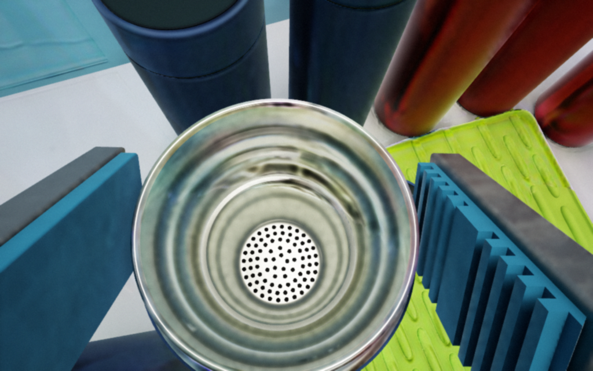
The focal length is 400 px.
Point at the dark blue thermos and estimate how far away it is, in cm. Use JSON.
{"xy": [287, 273], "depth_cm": 12.0}
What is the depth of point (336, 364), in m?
0.065
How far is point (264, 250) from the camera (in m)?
0.122
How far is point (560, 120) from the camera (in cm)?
34.3
